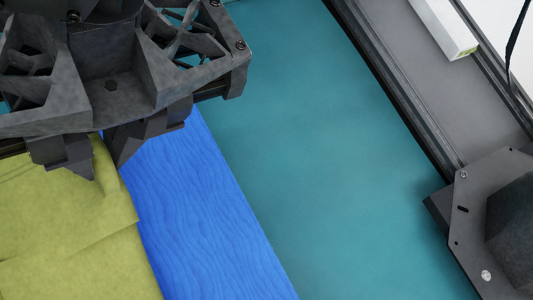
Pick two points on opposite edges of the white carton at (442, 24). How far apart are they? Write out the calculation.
True span ≈ 4.1 cm
Endpoints: (430, 33), (458, 14)
Span in pixels = √((458 - 430)² + (33 - 14)²) = 34 px
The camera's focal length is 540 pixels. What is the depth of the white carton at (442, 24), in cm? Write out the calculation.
Distance from the camera = focal length × true span / span in pixels = 540 × 4.1 / 34 = 65.1 cm
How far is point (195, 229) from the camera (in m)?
0.397
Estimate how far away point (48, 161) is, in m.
0.256
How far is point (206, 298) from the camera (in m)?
0.380
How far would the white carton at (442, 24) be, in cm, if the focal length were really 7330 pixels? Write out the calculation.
Distance from the camera = focal length × true span / span in pixels = 7330 × 4.1 / 34 = 883.9 cm
